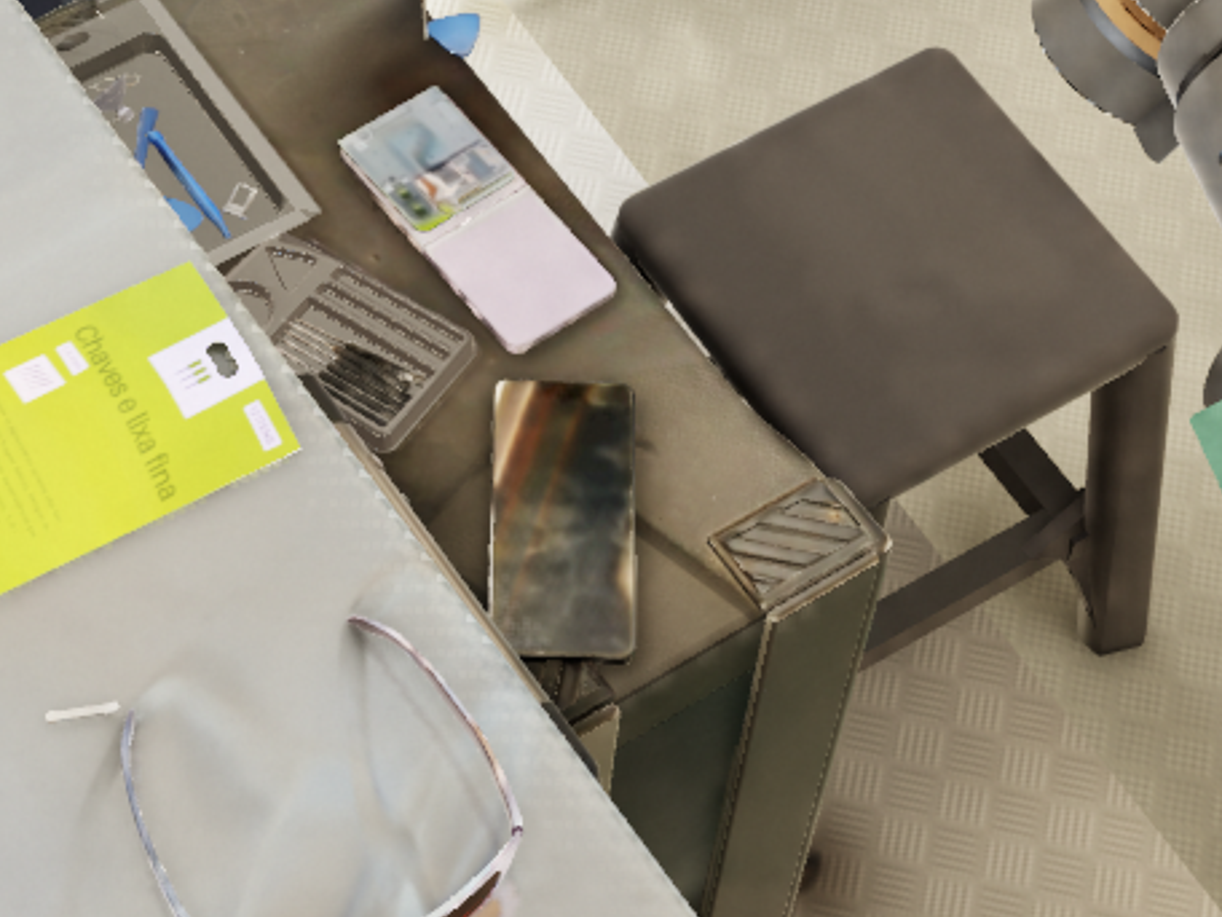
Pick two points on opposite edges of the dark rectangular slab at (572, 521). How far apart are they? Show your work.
True size ≈ 7.5 cm
Endpoints: (490, 521), (634, 521)
Apparent size = 634 - 490 = 144 px
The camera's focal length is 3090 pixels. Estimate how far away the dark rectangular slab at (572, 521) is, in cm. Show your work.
Distance = focal length · true size / apparent size = 3090 · 7.5 / 144 = 160.9 cm
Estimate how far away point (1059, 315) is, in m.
2.031
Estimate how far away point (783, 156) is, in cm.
209.1
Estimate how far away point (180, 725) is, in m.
1.282
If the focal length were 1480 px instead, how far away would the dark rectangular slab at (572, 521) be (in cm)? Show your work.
Distance = focal length · true size / apparent size = 1480 · 7.5 / 144 = 77.1 cm
